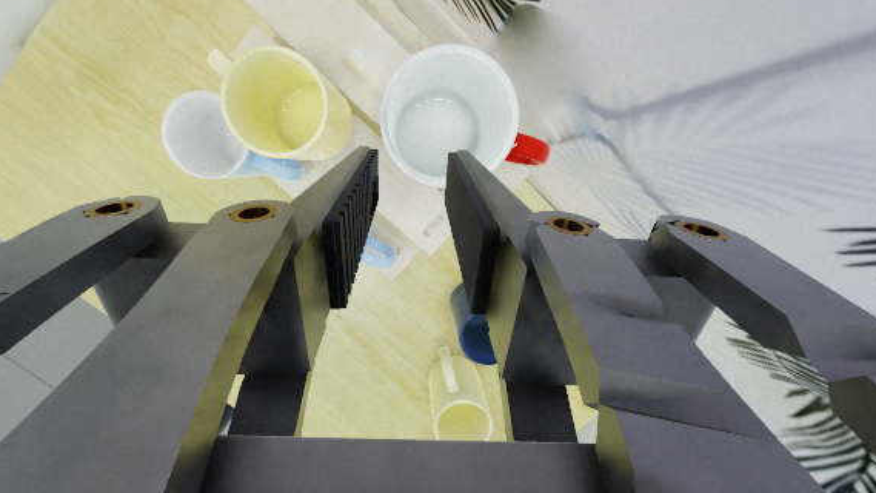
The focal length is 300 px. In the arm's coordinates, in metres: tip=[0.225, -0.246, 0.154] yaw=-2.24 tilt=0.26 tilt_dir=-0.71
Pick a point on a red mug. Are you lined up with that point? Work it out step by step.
Red mug: pixel (467, 108)
Spot straight below the gripper: (411, 173)
Error right in the picture ~ 0.046 m
Error up in the picture ~ 0.054 m
Picture right, in the arm's axes = (cos(yaw), sin(yaw)) = (cos(-2.24), sin(-2.24)) = (-0.620, -0.784)
Picture up, in the arm's axes = (-sin(yaw), cos(yaw)) = (0.784, -0.620)
Move = error right * picture right + error up * picture up = 0.046 * (-0.620, -0.784) + 0.054 * (0.784, -0.620) = (0.014, -0.070) m
New position = tip + move = (0.225, -0.246) + (0.014, -0.070) = (0.239, -0.316) m
Length of the move = sqrt(0.014**2 + (-0.070)**2) = 0.071 m
Lined up (within 0.02 m)? 0.071 >= 0.02, so no
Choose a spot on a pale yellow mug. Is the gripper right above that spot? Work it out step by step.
Pale yellow mug: pixel (448, 373)
Spot straight below the gripper: (411, 173)
Error right in the picture ~ 0.061 m
Error up in the picture ~ -0.272 m
Picture right, in the arm's axes = (cos(yaw), sin(yaw)) = (cos(-2.24), sin(-2.24)) = (-0.620, -0.784)
Picture up, in the arm's axes = (-sin(yaw), cos(yaw)) = (0.784, -0.620)
Move = error right * picture right + error up * picture up = 0.061 * (-0.620, -0.784) + (-0.272) * (0.784, -0.620) = (-0.251, 0.121) m
New position = tip + move = (0.225, -0.246) + (-0.251, 0.121) = (-0.026, -0.125) m
Length of the move = sqrt((-0.251)**2 + 0.121**2) = 0.279 m
Lined up (within 0.02 m)? 0.279 >= 0.02, so no
